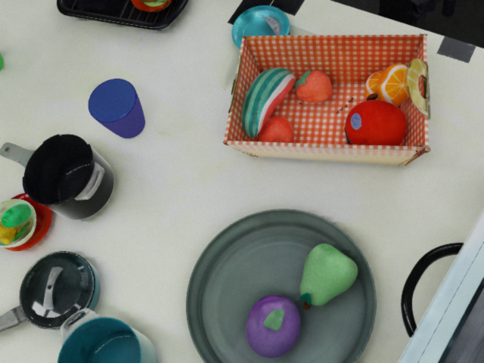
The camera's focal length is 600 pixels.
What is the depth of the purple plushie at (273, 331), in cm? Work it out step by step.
True span ≈ 7.8 cm
Edge pixels: (273, 294), (273, 358)
Span in pixels = 358 - 294 = 64 px
Depth = focal length * true span / span in pixels = 600 * 7.8 / 64 = 73.1 cm
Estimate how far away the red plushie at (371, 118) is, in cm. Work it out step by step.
True span ≈ 8.1 cm
Edge pixels: (346, 118), (406, 120)
Span in pixels = sqrt((406 - 346)^2 + (120 - 118)^2) = 60 px
Depth = focal length * true span / span in pixels = 600 * 8.1 / 60 = 81.0 cm
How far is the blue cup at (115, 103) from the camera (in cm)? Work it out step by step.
True span ≈ 9.6 cm
Edge pixels: (95, 88), (144, 125)
Span in pixels = sqrt((144 - 95)^2 + (125 - 88)^2) = 61 px
Depth = focal length * true span / span in pixels = 600 * 9.6 / 61 = 94.4 cm
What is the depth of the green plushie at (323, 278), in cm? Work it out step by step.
True span ≈ 8.7 cm
Edge pixels: (303, 307), (341, 253)
Span in pixels = sqrt((341 - 303)^2 + (307 - 253)^2) = 66 px
Depth = focal length * true span / span in pixels = 600 * 8.7 / 66 = 79.1 cm
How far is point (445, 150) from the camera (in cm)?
86.4
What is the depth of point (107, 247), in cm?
90.6
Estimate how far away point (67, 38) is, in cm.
109.2
